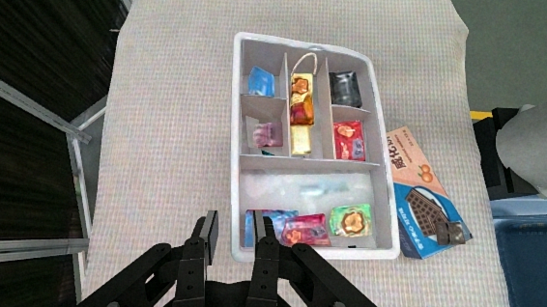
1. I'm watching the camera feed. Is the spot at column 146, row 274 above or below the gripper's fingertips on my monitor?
Below.
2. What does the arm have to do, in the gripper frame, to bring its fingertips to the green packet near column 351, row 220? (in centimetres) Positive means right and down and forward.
11, 3, 5
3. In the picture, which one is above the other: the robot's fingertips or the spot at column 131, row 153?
The spot at column 131, row 153.
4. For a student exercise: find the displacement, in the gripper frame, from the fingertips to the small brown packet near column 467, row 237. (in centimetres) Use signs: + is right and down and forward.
36, 13, 17
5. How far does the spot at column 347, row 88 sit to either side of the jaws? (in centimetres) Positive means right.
12
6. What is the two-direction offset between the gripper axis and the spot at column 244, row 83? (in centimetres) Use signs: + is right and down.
1, -10
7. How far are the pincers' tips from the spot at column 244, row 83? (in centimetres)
18
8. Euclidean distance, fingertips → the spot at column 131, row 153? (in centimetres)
36
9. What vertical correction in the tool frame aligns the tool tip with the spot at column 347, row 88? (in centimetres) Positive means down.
-9
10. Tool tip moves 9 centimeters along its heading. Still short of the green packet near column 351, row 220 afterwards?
No.
